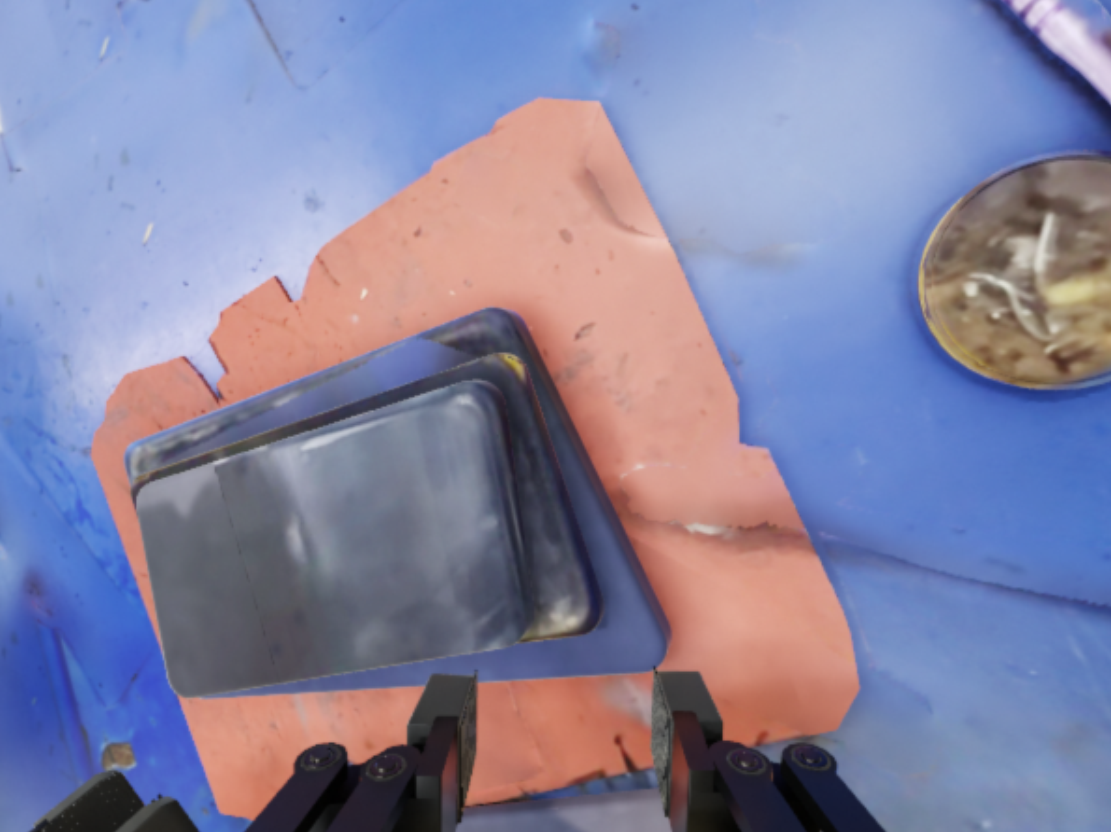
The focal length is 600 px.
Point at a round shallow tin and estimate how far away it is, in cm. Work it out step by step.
Pixel: (1035, 310)
Opposite edges: (1066, 149), (1066, 389)
Size in pixels = 389 - 149 = 240 px
Physical size: about 5.3 cm
Depth = focal length * physical size / size in pixels = 600 * 5.3 / 240 = 13.2 cm
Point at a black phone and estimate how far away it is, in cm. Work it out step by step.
Pixel: (322, 564)
Opposite edges: (316, 429), (357, 671)
Size in pixels = sqrt((357 - 316)^2 + (671 - 429)^2) = 245 px
Physical size: about 7.1 cm
Depth = focal length * physical size / size in pixels = 600 * 7.1 / 245 = 17.4 cm
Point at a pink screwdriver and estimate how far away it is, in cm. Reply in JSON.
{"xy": [1085, 43], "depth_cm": 12.8}
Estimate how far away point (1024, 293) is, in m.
0.14
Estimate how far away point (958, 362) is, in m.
0.15
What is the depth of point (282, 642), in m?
0.18
